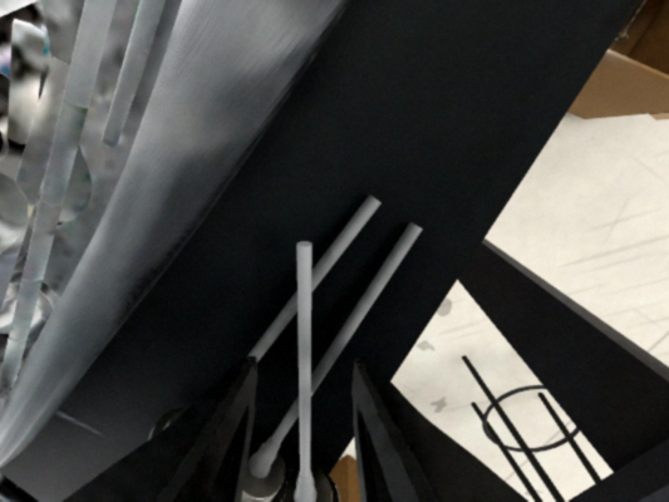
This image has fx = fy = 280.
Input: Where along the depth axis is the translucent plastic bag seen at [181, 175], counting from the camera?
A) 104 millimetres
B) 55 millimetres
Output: B
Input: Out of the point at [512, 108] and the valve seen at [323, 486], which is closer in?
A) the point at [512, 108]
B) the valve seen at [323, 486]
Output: A
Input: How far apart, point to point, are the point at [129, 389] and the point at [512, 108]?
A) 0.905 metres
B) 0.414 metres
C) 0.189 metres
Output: C
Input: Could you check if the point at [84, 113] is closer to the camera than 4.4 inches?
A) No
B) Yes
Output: B
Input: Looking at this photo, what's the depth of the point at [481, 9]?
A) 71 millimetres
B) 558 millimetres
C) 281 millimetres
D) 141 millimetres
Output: A
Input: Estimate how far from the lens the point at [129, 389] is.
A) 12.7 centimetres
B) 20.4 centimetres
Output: A
